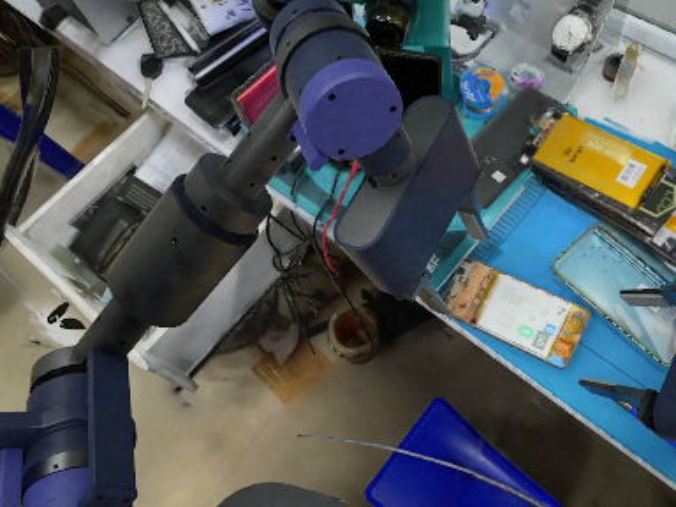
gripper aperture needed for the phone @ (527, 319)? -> 71 millimetres
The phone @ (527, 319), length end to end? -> 148 millimetres
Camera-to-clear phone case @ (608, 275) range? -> 702 millimetres
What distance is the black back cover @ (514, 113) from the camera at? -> 792 millimetres
